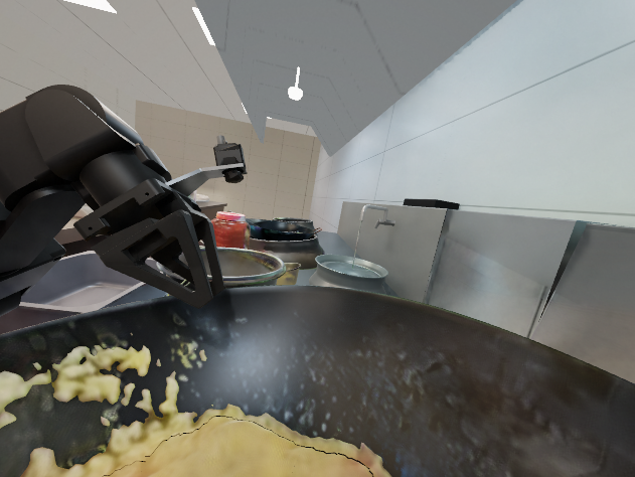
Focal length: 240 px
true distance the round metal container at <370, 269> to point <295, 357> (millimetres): 962
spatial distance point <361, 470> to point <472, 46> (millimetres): 1567
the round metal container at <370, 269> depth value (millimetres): 1227
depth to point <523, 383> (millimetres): 224
